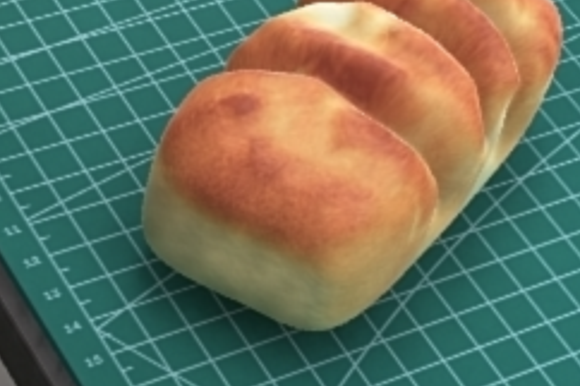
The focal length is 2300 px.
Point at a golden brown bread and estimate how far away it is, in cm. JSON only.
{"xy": [360, 169], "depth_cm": 49.3}
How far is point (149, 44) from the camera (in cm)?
57.5
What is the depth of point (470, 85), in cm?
51.3
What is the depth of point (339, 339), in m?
0.52
